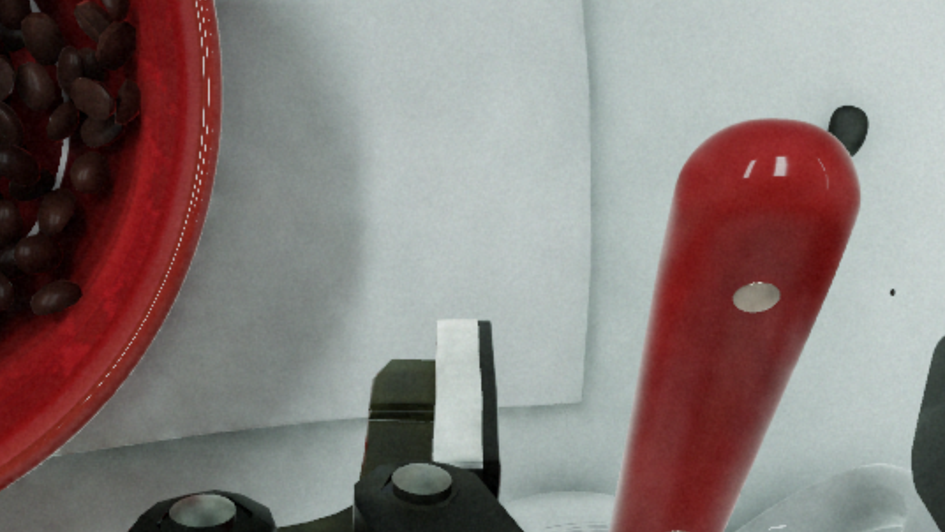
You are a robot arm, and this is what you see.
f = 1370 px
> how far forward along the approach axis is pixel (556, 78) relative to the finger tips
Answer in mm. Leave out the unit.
138
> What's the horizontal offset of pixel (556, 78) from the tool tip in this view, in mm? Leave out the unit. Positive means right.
-9
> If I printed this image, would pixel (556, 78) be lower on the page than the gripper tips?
no
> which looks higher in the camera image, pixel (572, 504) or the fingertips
the fingertips
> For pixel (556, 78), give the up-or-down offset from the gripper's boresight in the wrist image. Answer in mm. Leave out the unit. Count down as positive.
-7
